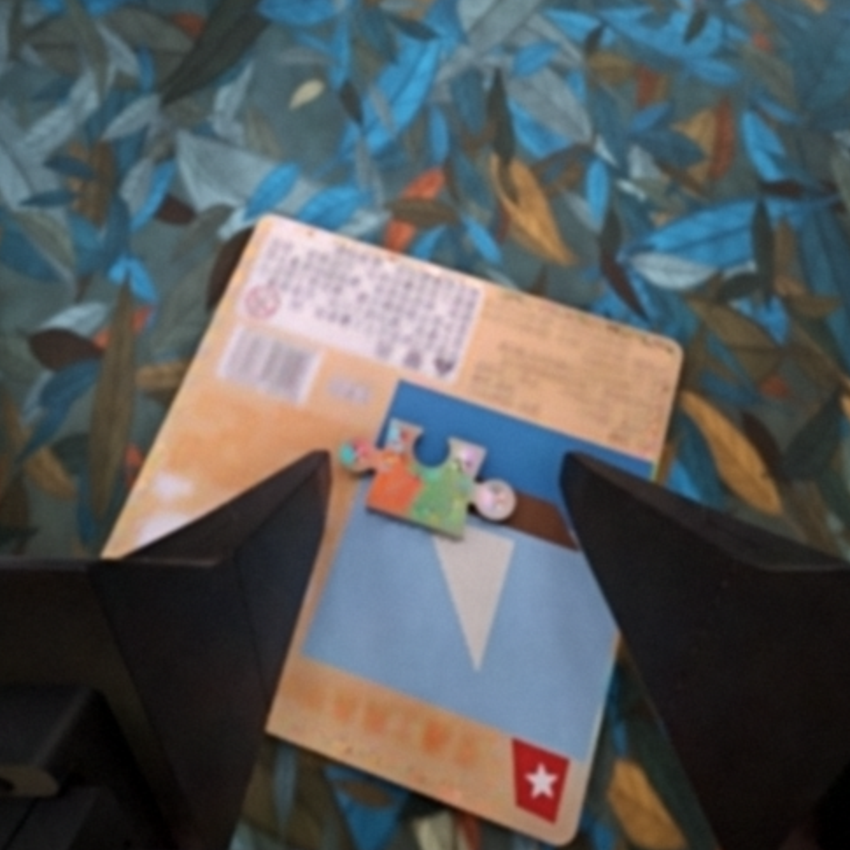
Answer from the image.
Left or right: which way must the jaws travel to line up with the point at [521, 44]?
right
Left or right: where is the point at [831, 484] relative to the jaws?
right
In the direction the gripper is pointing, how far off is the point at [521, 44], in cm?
12.0cm
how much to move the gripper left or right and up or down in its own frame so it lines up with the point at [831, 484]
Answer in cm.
12.3cm to the right, then 1.5cm down
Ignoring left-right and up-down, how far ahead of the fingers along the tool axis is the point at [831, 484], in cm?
1.8cm
